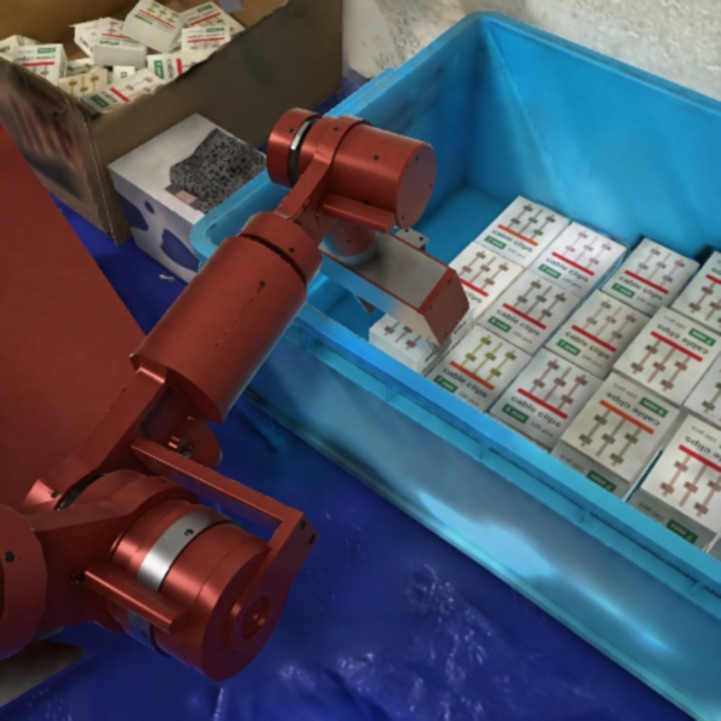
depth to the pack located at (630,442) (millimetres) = 724
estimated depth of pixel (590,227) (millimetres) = 954
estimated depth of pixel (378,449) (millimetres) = 730
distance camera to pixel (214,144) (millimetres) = 893
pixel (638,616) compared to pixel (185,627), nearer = pixel (185,627)
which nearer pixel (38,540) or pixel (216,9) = pixel (38,540)
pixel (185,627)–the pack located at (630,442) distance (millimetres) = 485
